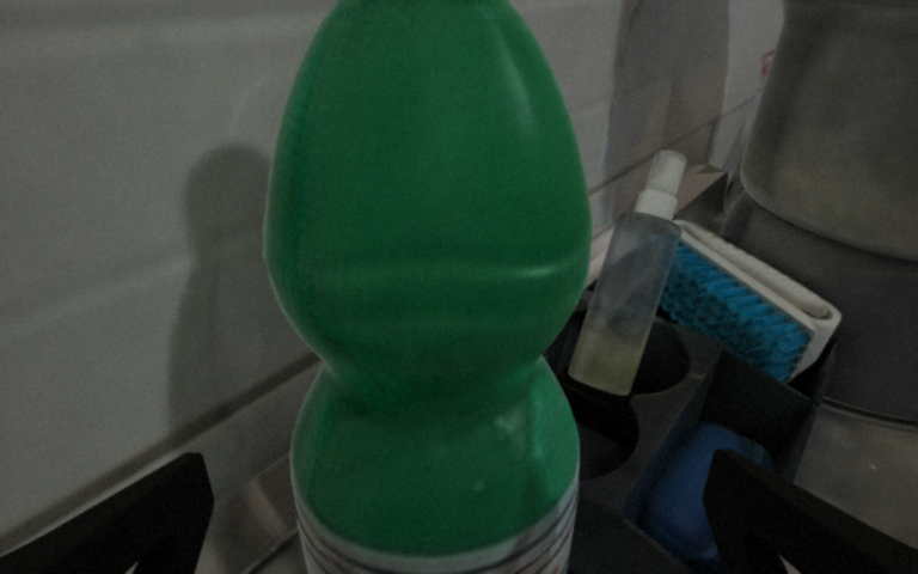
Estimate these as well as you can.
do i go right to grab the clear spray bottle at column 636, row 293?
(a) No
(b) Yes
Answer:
(b) Yes
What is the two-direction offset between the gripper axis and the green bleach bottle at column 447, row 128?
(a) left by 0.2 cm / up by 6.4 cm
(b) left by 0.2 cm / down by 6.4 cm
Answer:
(a) left by 0.2 cm / up by 6.4 cm
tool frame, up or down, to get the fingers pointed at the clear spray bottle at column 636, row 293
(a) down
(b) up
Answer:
(a) down
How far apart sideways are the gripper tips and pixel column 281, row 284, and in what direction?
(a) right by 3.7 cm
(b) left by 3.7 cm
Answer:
(b) left by 3.7 cm
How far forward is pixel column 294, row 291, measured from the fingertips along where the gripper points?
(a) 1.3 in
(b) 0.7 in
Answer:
(b) 0.7 in
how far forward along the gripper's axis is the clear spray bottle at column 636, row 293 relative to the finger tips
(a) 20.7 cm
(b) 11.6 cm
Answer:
(a) 20.7 cm
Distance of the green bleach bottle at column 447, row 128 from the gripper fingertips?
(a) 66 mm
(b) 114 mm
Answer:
(a) 66 mm
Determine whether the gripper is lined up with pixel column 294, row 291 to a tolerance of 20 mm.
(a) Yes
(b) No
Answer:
(b) No
